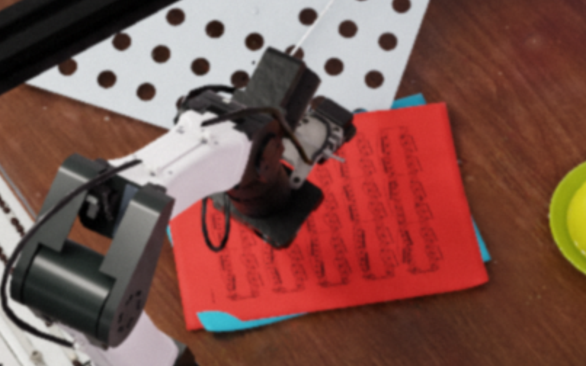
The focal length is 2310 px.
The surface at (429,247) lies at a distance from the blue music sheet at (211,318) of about twenty-three centimetres.
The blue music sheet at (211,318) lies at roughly two hundred twenty-two centimetres from the camera.
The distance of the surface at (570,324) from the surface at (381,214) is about twenty-two centimetres.
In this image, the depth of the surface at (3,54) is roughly one hundred twenty-two centimetres.
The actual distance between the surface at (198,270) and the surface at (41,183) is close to nineteen centimetres.
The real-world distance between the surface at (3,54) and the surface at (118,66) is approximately one hundred fourteen centimetres.
